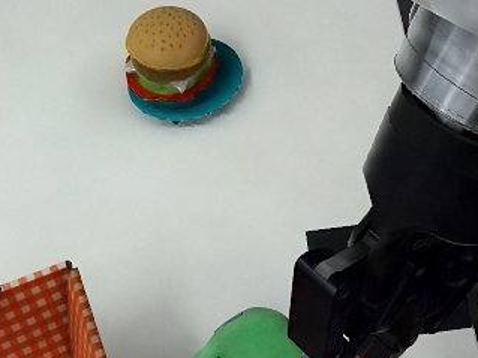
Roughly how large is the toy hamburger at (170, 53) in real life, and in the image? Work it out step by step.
Physical size ≈ 8.0 cm
Edges: (170, 5), (170, 103)
Size in pixels = 103 − 5 = 98 px
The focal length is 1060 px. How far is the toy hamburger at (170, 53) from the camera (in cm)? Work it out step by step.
Distance = focal length × physical size / size in pixels = 1060 × 8.0 / 98 = 86.5 cm
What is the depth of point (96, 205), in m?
0.84
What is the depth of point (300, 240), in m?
0.80
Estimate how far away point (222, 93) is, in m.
0.89
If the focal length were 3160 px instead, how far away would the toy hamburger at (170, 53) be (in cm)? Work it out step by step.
Distance = focal length × physical size / size in pixels = 3160 × 8.0 / 98 = 258.0 cm
